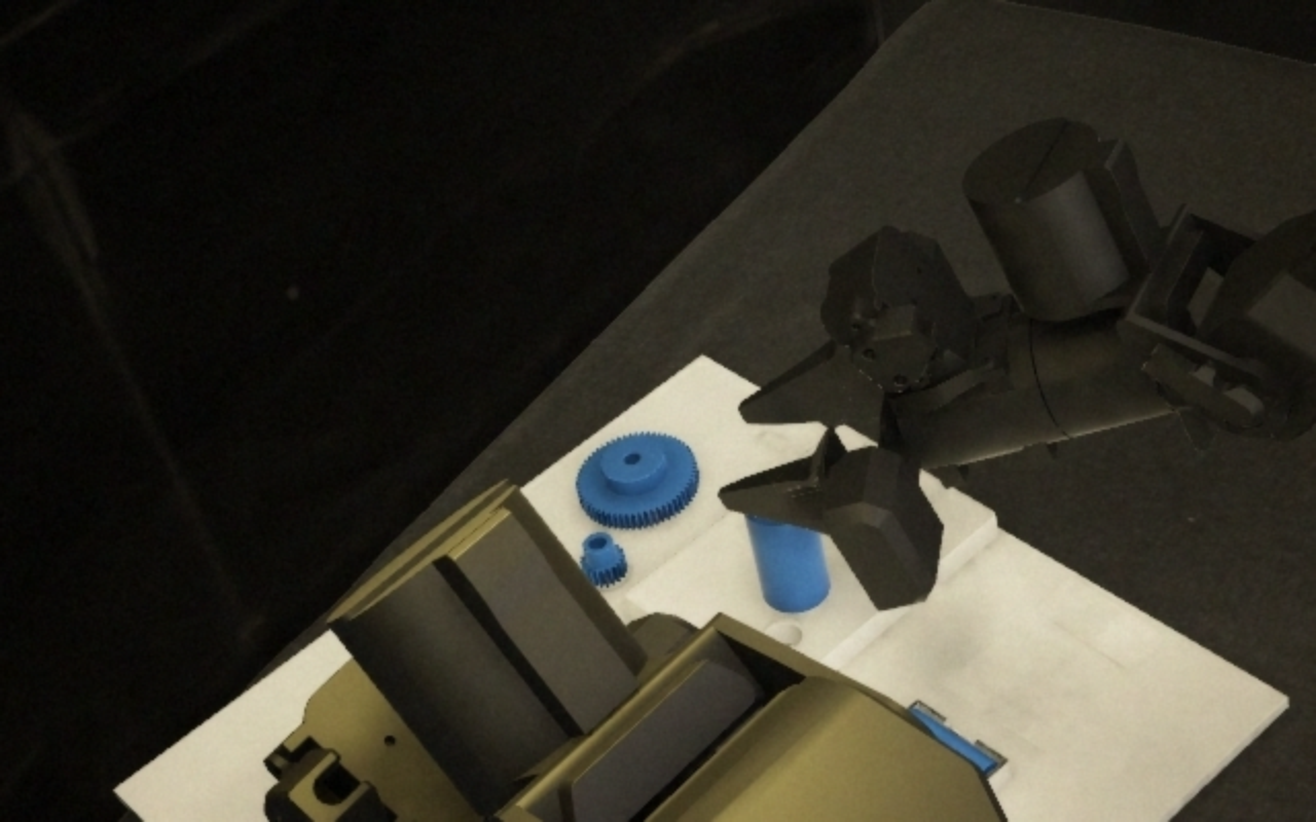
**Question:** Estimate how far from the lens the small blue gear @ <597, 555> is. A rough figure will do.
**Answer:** 116 cm.

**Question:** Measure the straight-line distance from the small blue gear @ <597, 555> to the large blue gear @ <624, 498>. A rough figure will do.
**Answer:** 5 cm.

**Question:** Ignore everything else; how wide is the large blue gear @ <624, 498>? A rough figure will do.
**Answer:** 6 cm.

